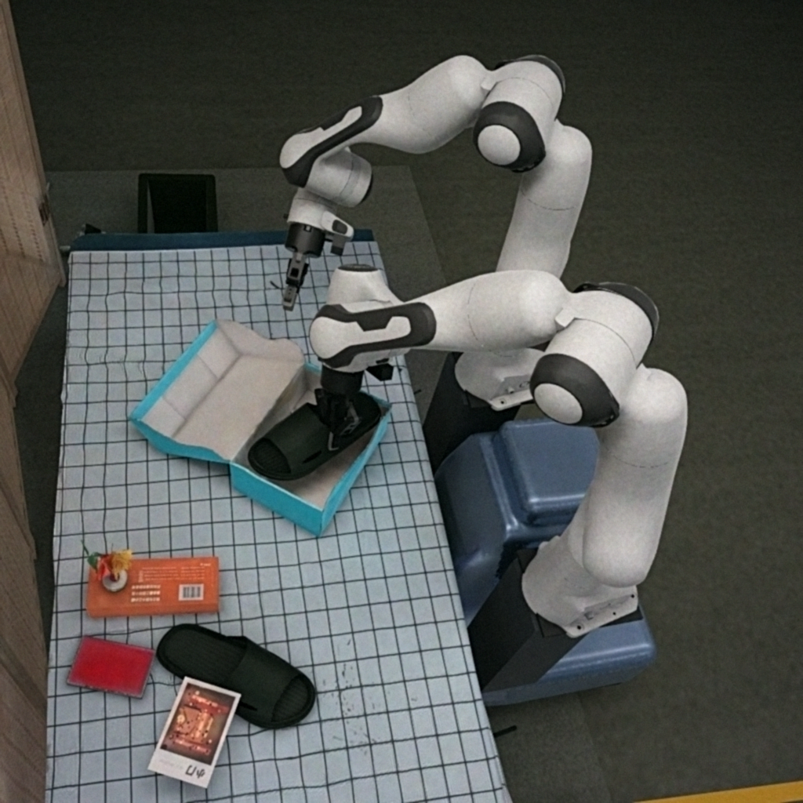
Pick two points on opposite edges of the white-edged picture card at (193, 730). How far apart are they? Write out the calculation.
Actual size ≈ 9.0 cm
Edge pixels: (167, 721), (223, 742)
Size in the image = √((223 - 167)² + (742 - 721)²) = 60 px
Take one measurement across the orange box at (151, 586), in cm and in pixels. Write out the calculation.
Actual size ≈ 21.2 cm
Edge pixels: (87, 589), (218, 583)
Size in the image = √((218 - 87)² + (589 - 583)²) = 131 px
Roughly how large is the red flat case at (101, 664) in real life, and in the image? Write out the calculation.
Actual size ≈ 12.4 cm
Edge pixels: (73, 659), (149, 674)
Size in the image = √((149 - 73)² + (674 - 659)²) = 77 px
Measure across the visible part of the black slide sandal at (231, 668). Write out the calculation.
Actual size ≈ 27.1 cm
Edge pixels: (169, 629), (306, 716)
Size in the image = √((306 - 169)² + (716 - 629)²) = 162 px
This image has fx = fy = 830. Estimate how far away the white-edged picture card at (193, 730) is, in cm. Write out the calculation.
Depth = focal length · actual size / size in the image = 830 · 9.0 / 60 = 124.5 cm
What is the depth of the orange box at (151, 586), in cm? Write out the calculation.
Depth = focal length · actual size / size in the image = 830 · 21.2 / 131 = 134.3 cm
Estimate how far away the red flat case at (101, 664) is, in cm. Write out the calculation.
Depth = focal length · actual size / size in the image = 830 · 12.4 / 77 = 133.7 cm
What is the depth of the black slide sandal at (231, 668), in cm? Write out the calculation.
Depth = focal length · actual size / size in the image = 830 · 27.1 / 162 = 138.8 cm
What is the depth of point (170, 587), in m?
1.39
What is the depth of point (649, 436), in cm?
106.3
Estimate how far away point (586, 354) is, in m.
1.01
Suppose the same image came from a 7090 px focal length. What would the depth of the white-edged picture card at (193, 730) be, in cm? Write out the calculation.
Depth = focal length · actual size / size in the image = 7090 · 9.0 / 60 = 1063.5 cm
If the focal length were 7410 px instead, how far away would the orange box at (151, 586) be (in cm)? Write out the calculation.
Depth = focal length · actual size / size in the image = 7410 · 21.2 / 131 = 1199.2 cm
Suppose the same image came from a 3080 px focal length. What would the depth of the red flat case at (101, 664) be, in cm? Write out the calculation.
Depth = focal length · actual size / size in the image = 3080 · 12.4 / 77 = 496.0 cm
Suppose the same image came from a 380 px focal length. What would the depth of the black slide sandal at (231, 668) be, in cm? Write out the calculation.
Depth = focal length · actual size / size in the image = 380 · 27.1 / 162 = 63.6 cm
